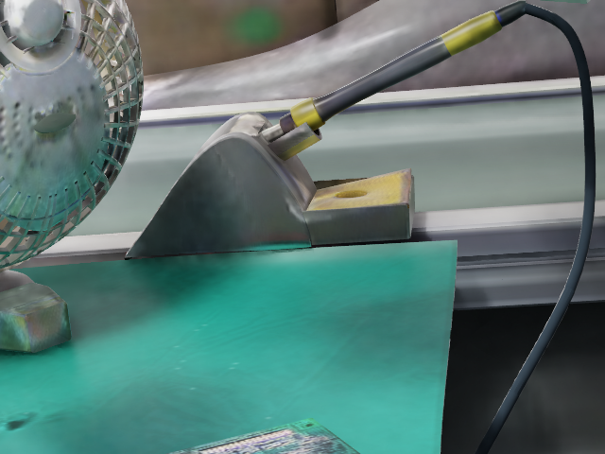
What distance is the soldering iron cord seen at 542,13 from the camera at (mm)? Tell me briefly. 1039 millimeters, roughly.
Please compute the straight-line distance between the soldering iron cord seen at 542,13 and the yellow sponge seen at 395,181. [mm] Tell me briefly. roughly 144 millimeters
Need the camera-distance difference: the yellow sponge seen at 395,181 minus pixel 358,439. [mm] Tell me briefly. 325 millimeters behind.
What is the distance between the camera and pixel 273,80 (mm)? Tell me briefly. That's 1593 millimeters.
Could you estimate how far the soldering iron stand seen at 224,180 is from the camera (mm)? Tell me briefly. About 1050 millimeters.
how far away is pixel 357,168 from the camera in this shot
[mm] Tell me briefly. I'd estimate 1309 millimeters.
